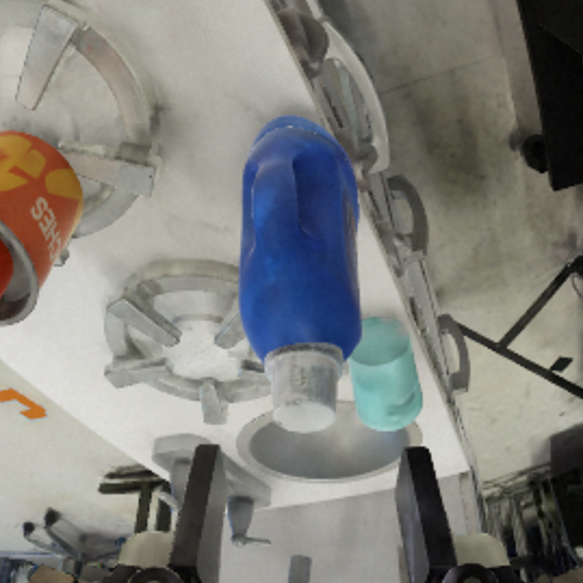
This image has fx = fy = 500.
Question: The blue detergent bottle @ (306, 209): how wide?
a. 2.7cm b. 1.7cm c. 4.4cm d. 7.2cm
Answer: c.

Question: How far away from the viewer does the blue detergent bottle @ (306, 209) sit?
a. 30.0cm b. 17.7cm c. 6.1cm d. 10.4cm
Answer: b.

